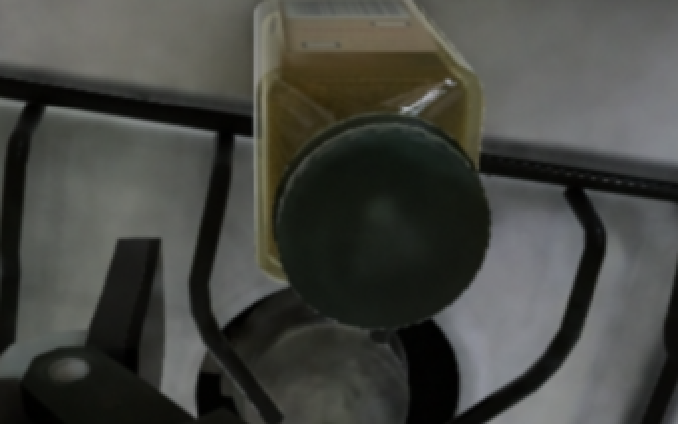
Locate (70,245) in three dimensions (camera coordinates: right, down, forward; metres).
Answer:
(-0.095, 0.012, 0.331)

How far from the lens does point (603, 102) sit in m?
0.303

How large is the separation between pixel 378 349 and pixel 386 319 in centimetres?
15.6

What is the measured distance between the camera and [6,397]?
11.3 centimetres

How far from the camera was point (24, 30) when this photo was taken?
0.902 ft

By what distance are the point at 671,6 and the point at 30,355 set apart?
234 mm

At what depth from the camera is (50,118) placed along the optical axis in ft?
1.017

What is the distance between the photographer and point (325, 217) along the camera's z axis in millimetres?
183

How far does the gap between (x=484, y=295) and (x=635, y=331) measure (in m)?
0.056

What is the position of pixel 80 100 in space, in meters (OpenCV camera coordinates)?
(-0.078, -0.034, 0.283)

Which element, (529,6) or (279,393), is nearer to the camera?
(529,6)

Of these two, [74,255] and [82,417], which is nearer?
[82,417]

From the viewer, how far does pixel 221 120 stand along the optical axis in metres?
0.291

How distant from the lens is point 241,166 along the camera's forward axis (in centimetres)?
32.6

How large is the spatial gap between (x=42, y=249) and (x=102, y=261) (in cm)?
2.1

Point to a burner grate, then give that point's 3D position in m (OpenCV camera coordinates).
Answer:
[134,106], at (-0.062, -0.032, 0.286)

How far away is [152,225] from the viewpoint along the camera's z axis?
0.331m
